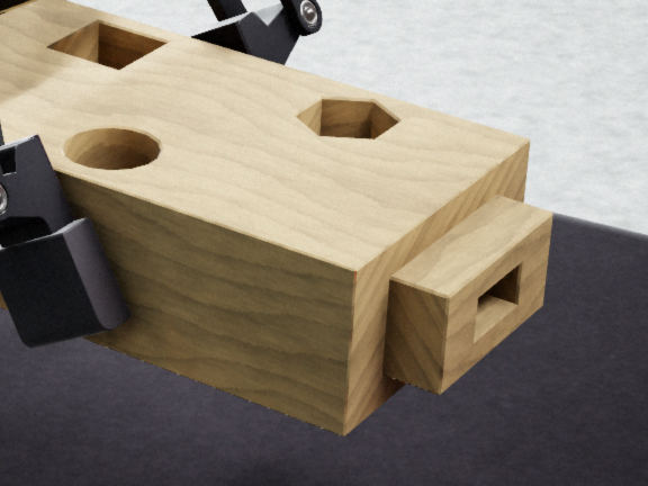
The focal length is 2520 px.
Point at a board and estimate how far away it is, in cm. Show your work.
Pixel: (223, 224)
Edge pixels: (55, 173), (530, 315)
Apparent size = sqrt((530 - 55)^2 + (315 - 173)^2) = 496 px
True size: about 8.1 cm
Depth = focal length * true size / apparent size = 2520 * 8.1 / 496 = 41.2 cm
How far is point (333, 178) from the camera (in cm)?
40.8
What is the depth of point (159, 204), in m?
0.40
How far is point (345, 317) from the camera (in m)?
0.39
